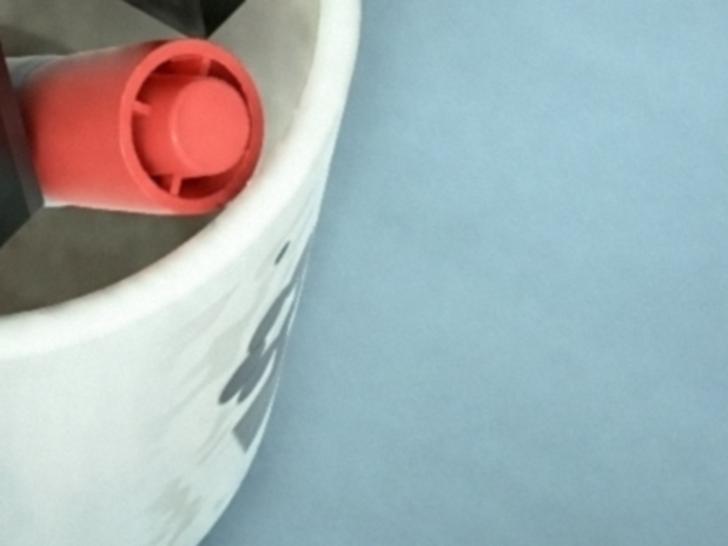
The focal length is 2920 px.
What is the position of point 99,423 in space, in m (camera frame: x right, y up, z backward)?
(-0.028, -0.016, -0.315)

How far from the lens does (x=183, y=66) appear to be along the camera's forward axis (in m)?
0.307

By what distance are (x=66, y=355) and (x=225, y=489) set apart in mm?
85

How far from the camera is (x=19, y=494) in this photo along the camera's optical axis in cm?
32.5

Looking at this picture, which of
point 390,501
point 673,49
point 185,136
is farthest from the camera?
point 673,49

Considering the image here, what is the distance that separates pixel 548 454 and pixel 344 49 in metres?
0.109

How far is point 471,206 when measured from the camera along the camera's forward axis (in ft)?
1.370

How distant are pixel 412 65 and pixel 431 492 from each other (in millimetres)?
66

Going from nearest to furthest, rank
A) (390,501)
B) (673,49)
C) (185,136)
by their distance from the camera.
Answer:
(185,136)
(390,501)
(673,49)

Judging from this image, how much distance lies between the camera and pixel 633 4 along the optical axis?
0.434 m

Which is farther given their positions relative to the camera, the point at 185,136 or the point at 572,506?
the point at 572,506

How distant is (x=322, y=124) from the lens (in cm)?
30.5

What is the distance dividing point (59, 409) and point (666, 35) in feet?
0.509

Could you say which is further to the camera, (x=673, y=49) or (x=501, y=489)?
(x=673, y=49)

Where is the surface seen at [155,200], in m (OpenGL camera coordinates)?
(-0.021, 0.007, -0.300)

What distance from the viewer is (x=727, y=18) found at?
43.4cm

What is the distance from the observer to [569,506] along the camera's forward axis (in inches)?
15.76

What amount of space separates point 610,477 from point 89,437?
0.351 feet

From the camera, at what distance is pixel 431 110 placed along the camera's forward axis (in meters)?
0.423

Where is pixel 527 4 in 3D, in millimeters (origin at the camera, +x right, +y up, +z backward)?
(24, 40, -432)

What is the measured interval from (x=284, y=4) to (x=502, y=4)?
0.099 meters

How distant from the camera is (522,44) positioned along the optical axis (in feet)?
1.408

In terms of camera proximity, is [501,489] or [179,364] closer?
[179,364]
